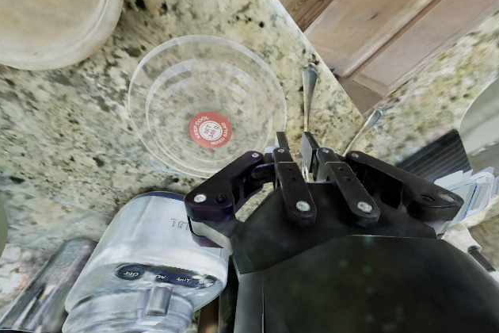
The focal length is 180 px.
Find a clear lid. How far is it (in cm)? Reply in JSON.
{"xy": [200, 116], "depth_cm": 21.9}
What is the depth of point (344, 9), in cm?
71.8
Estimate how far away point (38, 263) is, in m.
0.37
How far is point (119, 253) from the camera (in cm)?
22.9
